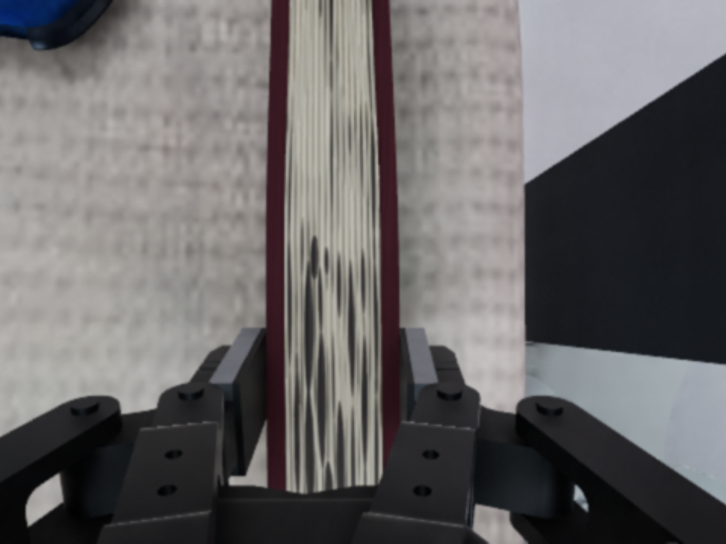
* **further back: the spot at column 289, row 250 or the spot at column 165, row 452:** The spot at column 289, row 250
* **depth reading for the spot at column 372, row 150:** 15.7 cm
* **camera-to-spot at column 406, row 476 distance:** 8.5 cm
